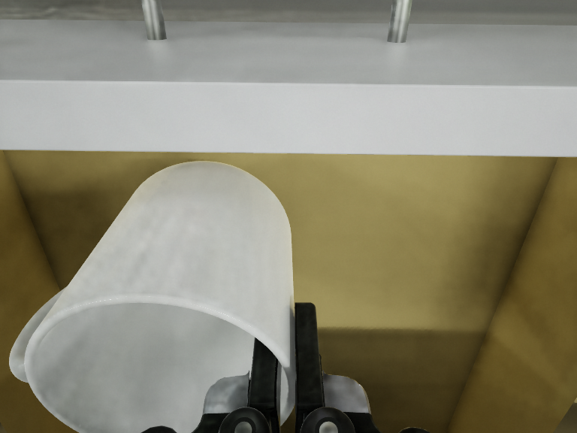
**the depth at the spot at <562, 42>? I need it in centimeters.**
Roughly 16.4 cm.

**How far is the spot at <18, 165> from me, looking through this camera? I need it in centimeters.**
It's 22.0 cm away.

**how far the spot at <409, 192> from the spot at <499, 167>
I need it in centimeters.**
It comes to 5.1 cm.

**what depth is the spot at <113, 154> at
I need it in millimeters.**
The camera is 215 mm from the spot at <113, 154>.

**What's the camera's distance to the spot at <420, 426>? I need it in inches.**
Roughly 14.0 in from the viewpoint.

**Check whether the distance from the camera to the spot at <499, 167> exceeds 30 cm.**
nope

